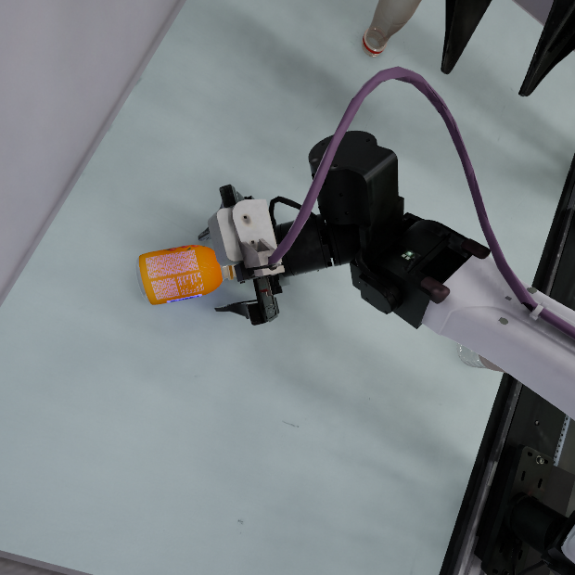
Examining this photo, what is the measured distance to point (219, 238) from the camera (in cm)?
24.1

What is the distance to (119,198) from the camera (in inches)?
16.21

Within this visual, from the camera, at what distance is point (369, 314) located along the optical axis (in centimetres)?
48.0

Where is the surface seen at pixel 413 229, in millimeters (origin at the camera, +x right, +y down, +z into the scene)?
(112, -51, 281)

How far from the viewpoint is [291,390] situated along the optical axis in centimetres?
43.8

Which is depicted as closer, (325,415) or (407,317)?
(407,317)

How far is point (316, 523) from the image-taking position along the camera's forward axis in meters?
0.427

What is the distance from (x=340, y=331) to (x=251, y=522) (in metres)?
0.289

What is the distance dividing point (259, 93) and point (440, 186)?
0.329m

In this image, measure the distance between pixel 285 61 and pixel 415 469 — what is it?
2.156ft

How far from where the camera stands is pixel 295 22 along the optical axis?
19.73 inches

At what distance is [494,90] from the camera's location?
1.921 feet

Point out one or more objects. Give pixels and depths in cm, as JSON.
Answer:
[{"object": "translucent bottle", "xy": [399, 1], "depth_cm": 43.1}, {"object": "orange bottle", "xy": [198, 264], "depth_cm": 36.5}]

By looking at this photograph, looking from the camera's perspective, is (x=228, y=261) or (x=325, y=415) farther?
(x=325, y=415)

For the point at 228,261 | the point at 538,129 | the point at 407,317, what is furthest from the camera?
the point at 538,129

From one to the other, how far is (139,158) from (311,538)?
57.4 centimetres

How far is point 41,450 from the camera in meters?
0.360

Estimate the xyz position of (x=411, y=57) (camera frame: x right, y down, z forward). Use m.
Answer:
(0.210, -0.388, 0.548)
